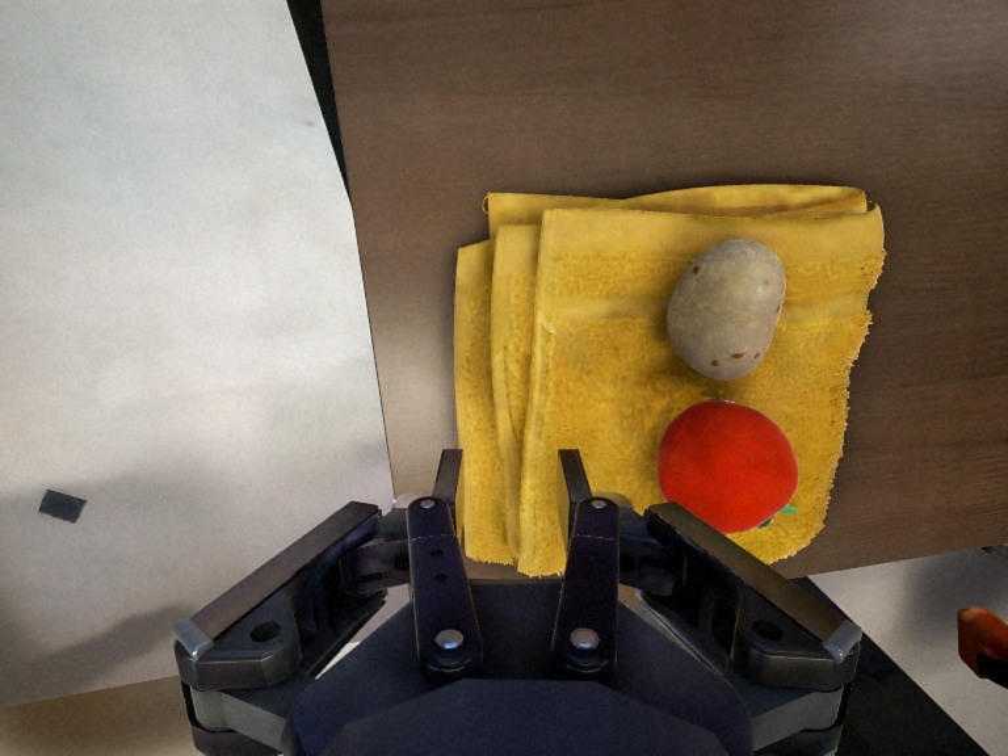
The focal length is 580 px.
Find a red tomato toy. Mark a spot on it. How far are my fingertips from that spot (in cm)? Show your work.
Where the fingertips would meet: pixel (510, 474), depth ~ 21.0 cm
Red tomato toy: pixel (700, 446), depth ~ 21.5 cm
Ahead = object depth - fingertip depth = 21.5 - 21.0 = 0.5 cm
Right of the fingertips ~ 7.0 cm
Down from the fingertips ~ -0.9 cm
Total distance = sqrt(ahead**2 + right**2 + down**2) = sqrt(0.5**2 + 7.0**2 + (-0.9)**2) = 7.1 cm
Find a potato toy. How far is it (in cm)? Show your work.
Pixel: (752, 280)
Edge pixels: (702, 374), (748, 240)
Span in the image = sqrt((748 - 702)**2 + (374 - 240)**2) = 142 px
Real span ~ 5.2 cm
Distance = focal length * real span / span in the image = 580 * 5.2 / 142 = 21.2 cm
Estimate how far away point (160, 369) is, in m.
0.92
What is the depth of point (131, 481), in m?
0.97
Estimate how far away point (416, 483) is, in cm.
27.3
